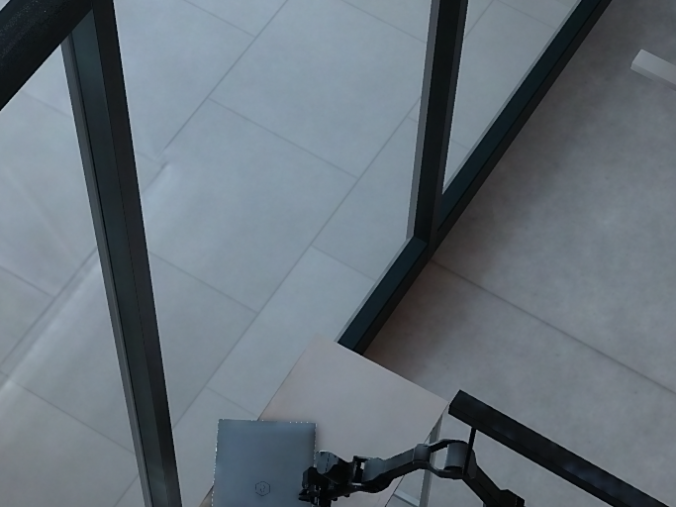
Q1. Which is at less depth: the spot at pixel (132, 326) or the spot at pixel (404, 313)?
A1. The spot at pixel (132, 326)

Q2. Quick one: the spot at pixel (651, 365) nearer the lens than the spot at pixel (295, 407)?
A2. No

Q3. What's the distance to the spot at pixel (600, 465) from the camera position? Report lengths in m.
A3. 5.32 meters

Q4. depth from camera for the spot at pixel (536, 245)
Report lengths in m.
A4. 5.71 meters

